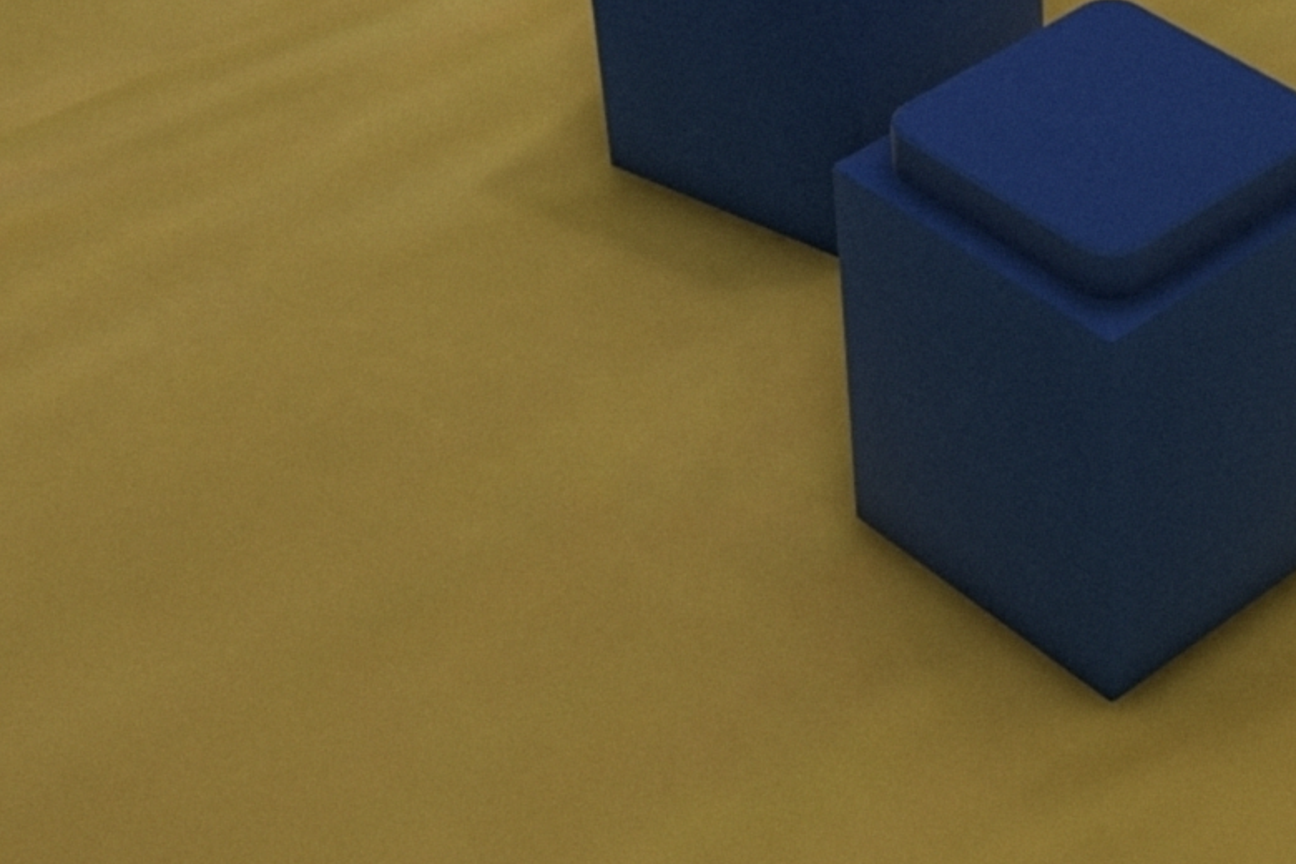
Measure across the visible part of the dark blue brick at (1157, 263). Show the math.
Actual span ≈ 5.3 cm
Opposite edges: (932, 573), (1287, 86)
Span in pixels = √((1287 − 932)² + (573 − 86)²) = 603 px
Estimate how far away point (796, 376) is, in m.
0.300
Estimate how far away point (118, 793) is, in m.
0.261
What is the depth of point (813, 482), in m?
0.288
